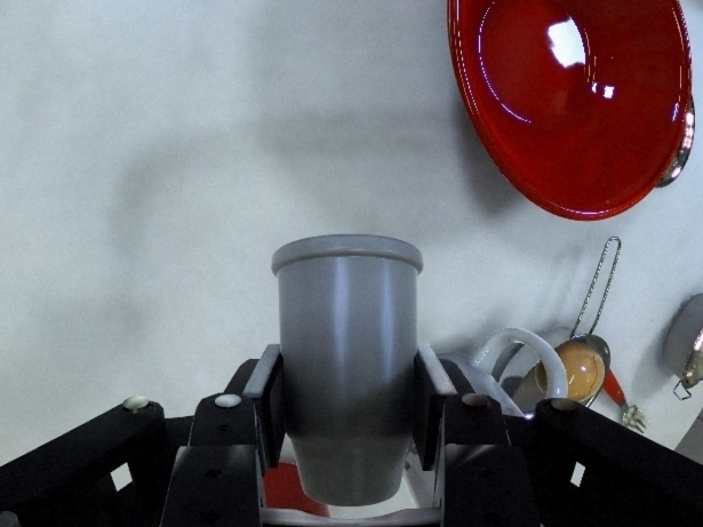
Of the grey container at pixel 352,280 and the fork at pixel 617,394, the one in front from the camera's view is the grey container.
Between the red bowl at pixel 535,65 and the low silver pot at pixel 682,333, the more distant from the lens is the low silver pot.
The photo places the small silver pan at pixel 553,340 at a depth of 25 cm.
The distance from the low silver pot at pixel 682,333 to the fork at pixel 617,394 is 9 cm.
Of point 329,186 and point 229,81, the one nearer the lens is point 229,81.
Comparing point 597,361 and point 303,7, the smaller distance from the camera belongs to point 303,7.
